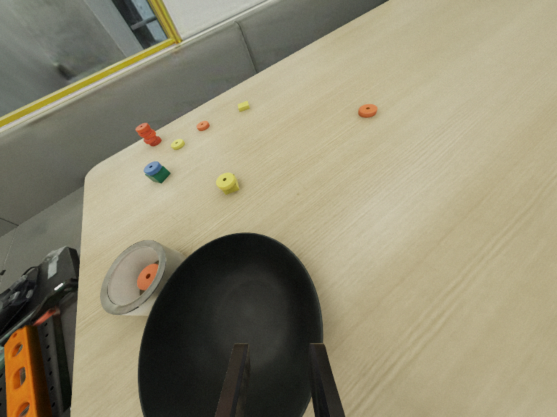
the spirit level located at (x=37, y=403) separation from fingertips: 44.6 cm.
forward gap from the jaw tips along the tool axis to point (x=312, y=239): 16.3 cm.
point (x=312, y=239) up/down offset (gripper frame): 1.5 cm down.
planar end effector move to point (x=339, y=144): 12.1 cm to the right, then 12.5 cm up.
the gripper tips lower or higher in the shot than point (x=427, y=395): Higher.
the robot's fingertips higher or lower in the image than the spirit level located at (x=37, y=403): Higher.
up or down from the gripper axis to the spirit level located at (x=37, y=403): Down.
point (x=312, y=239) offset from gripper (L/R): 5.0 cm to the right.
